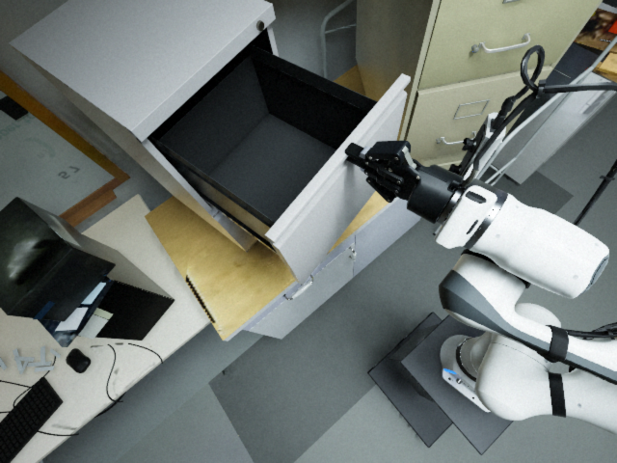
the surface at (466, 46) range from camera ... 68.1 centimetres
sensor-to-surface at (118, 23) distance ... 63.4 centimetres
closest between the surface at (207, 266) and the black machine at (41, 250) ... the black machine at (41, 250)
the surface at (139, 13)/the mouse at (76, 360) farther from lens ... the mouse at (76, 360)
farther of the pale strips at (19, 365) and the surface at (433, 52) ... the pale strips at (19, 365)
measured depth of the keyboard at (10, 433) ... 114.0 centimetres
